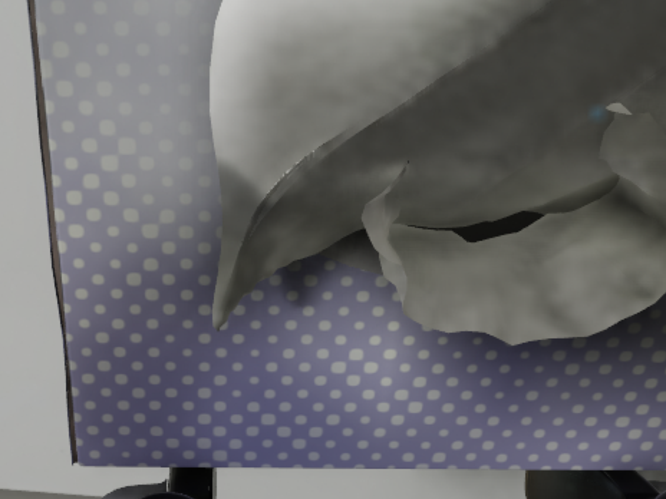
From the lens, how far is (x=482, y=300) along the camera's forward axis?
0.091 m

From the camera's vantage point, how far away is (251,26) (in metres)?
0.064

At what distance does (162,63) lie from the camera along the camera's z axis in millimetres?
92

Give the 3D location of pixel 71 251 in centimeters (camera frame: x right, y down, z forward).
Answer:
(-3.7, 0.0, 10.3)

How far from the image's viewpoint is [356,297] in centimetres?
11.2

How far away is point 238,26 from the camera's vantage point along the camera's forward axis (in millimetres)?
65

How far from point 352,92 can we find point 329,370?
0.066m

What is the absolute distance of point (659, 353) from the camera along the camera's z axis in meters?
0.123

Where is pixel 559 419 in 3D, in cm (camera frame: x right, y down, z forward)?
(3.5, 2.6, 12.7)

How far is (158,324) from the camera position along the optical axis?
0.361 ft

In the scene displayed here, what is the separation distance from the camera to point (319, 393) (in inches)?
4.70

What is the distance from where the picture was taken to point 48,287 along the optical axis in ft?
0.811

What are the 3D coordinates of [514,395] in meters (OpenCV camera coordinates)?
(0.027, 0.022, 0.124)
